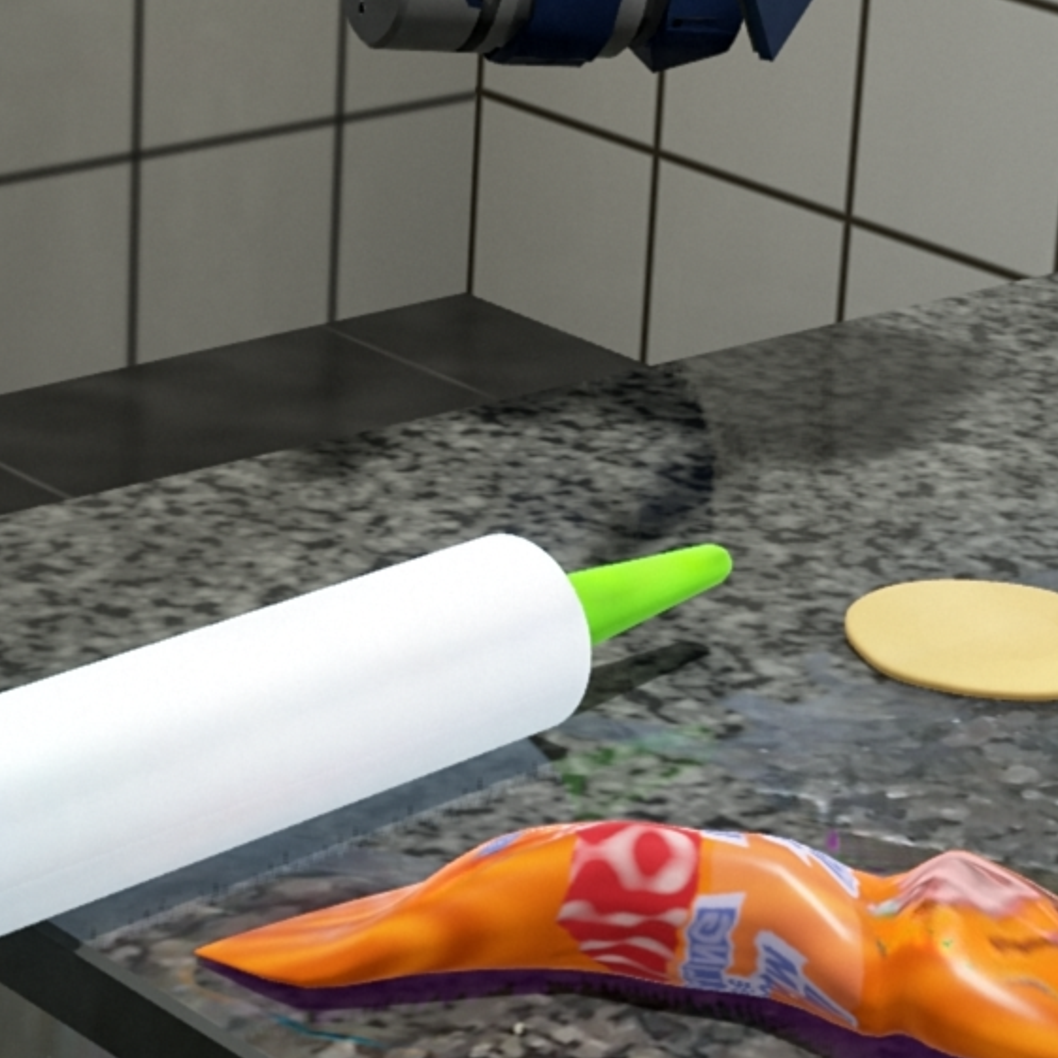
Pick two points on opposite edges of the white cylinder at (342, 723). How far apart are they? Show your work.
Real size ≈ 4.7 cm
Edges: (296, 599), (369, 795)
Size in the image = √((369 - 296)² + (795 - 599)²) = 209 px
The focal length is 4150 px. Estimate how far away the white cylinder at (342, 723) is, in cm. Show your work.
Distance = focal length × real size / size in the image = 4150 × 4.7 / 209 = 93.3 cm
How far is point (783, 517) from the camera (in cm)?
114.3
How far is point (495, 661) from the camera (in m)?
0.946
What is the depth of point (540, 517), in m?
1.127
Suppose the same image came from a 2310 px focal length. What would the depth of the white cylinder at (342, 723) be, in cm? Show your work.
Distance = focal length × real size / size in the image = 2310 × 4.7 / 209 = 51.9 cm
